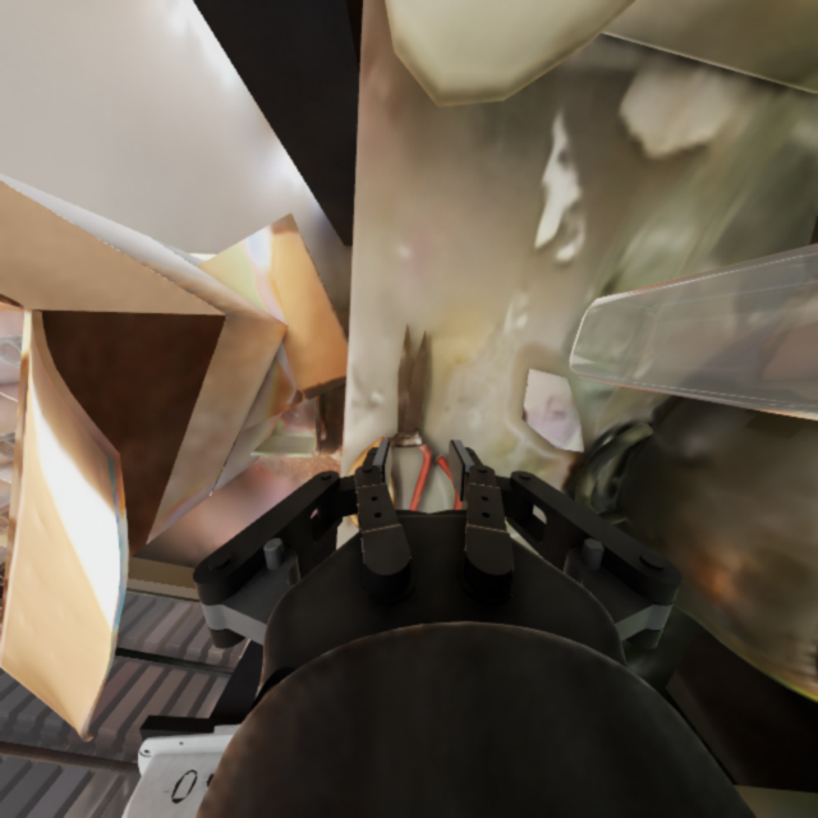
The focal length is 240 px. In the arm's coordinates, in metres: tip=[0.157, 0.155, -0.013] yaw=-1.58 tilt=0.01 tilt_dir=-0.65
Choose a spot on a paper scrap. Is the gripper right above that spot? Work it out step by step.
Paper scrap: at (545, 413)
Going straight down, the gripper lands at: (416, 427)
Error right in the picture ≈ 0.115 m
Error up in the picture ≈ 0.013 m
Picture right, in the arm's axes = (cos(yaw), sin(yaw)) = (cos(-1.58), sin(-1.58)) = (-0.009, -1.000)
Picture up, in the arm's axes = (-sin(yaw), cos(yaw)) = (1.000, -0.009)
Move = error right × picture right + error up × picture up = 0.115 × (-0.009, -1.000) + 0.013 × (1.000, -0.009) = (0.012, -0.115) m
New position = tip + move = (0.157, 0.155) + (0.012, -0.115) = (0.169, 0.040) m
Distance to move = √(0.012² + (-0.115)²) = 0.116 m
Lined up (within 0.02 m)? 0.116 ≥ 0.02, so no
